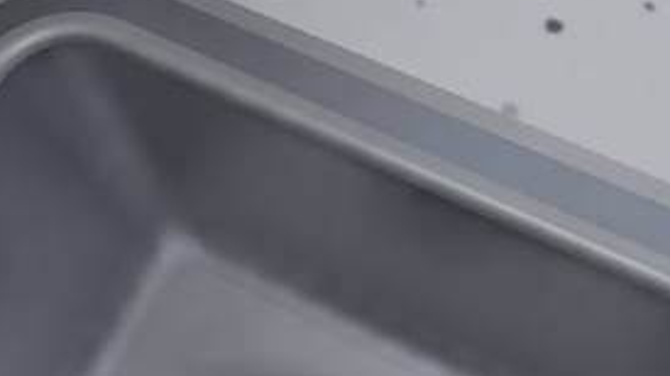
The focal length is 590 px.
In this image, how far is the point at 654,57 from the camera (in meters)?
0.093

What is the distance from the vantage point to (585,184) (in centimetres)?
8.5

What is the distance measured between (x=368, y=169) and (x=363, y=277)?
4.5 centimetres

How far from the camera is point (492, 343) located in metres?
0.124

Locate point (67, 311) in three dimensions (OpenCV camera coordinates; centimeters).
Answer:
(-5.8, 2.7, 12.7)

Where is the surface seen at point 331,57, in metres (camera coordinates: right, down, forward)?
(-0.001, -0.020, 0.092)

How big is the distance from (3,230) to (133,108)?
3.1 cm

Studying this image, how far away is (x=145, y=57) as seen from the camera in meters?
0.091

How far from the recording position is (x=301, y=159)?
94mm

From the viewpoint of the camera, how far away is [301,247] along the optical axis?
12.9 centimetres

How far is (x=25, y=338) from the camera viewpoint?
11.7 cm

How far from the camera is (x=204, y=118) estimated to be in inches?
3.85

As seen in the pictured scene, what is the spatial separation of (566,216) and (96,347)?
0.109 meters

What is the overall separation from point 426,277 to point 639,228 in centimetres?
3.9

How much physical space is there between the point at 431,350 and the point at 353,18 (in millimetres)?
80

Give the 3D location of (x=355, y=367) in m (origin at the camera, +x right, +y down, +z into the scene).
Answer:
(0.005, 0.042, 0.139)

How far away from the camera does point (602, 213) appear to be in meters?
0.083

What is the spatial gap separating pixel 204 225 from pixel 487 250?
0.253 ft
